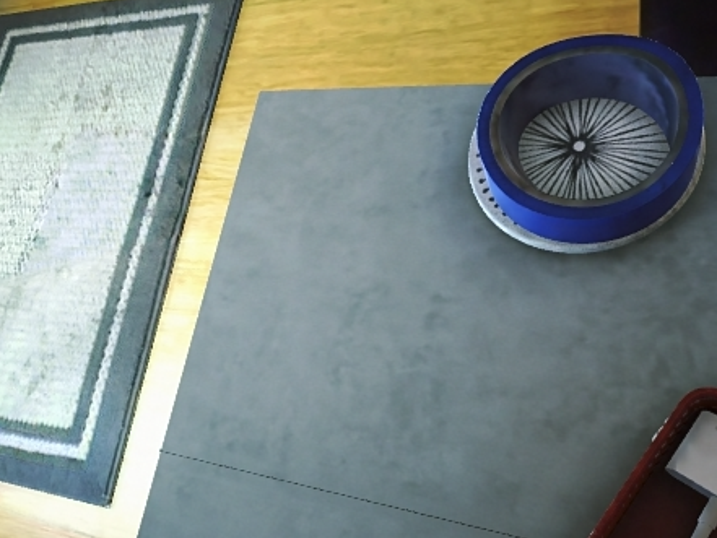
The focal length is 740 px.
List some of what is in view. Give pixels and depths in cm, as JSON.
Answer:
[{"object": "door mat", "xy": [121, 98], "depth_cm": 156.6}, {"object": "blue tape roll", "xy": [630, 73], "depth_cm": 35.7}]

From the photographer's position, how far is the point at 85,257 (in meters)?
1.436

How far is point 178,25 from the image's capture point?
159.0 cm

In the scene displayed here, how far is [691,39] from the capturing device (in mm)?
647

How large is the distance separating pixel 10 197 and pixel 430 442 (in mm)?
1482

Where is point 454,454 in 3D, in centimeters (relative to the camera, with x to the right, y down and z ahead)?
(4.2, 8.3, 34.1)

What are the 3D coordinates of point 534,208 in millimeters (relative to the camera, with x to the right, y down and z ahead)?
(76, -26, 337)

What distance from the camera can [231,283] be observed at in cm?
41.0

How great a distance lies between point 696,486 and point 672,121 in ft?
0.522

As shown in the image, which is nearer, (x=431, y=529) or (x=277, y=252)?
(x=431, y=529)

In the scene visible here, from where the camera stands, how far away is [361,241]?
0.395 m

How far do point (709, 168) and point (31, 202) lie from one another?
147.3 centimetres

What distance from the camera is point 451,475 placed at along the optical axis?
338mm

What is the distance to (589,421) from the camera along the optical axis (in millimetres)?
329

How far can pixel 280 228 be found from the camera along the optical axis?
0.413 metres

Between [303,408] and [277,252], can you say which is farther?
[277,252]

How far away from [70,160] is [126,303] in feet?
1.310

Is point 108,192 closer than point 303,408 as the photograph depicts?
No
